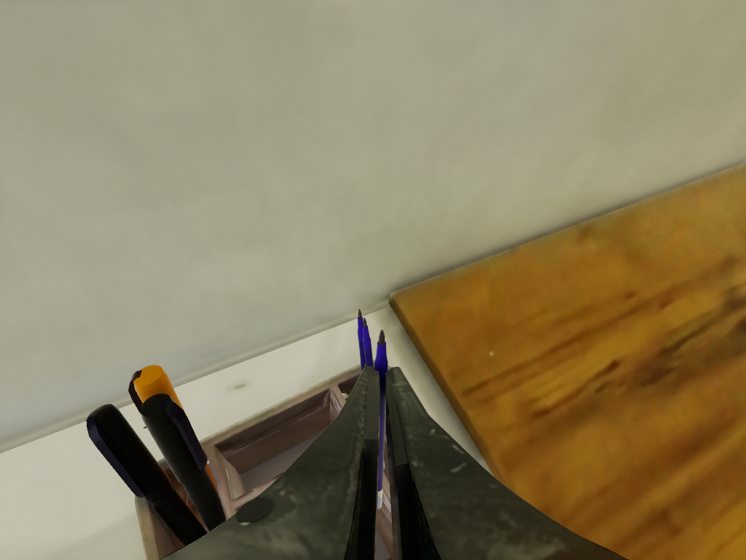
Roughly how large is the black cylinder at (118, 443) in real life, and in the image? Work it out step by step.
Real size ≈ 5.1 cm
Edge pixels: (93, 410), (160, 499)
Apparent size = sqrt((160 - 93)^2 + (499 - 410)^2) = 111 px
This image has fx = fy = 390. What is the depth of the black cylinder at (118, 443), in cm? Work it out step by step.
Distance = focal length * real size / apparent size = 390 * 5.1 / 111 = 17.9 cm
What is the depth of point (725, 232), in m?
0.439
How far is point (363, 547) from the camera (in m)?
0.062
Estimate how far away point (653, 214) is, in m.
0.443
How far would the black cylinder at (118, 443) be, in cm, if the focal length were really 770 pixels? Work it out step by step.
Distance = focal length * real size / apparent size = 770 * 5.1 / 111 = 35.4 cm
